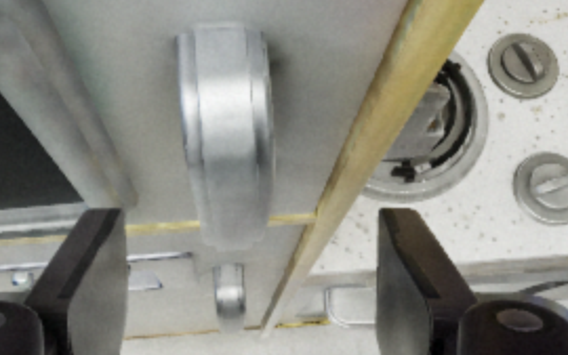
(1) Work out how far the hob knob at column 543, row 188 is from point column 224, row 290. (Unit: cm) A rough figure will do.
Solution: roughly 23 centimetres
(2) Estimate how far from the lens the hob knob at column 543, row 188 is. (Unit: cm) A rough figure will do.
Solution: roughly 50 centimetres
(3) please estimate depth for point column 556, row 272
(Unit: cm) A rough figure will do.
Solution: roughly 61 centimetres
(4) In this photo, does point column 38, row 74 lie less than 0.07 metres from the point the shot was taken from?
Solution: no
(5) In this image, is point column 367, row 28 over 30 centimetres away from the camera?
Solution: no
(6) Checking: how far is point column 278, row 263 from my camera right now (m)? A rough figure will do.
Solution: roughly 0.47 metres
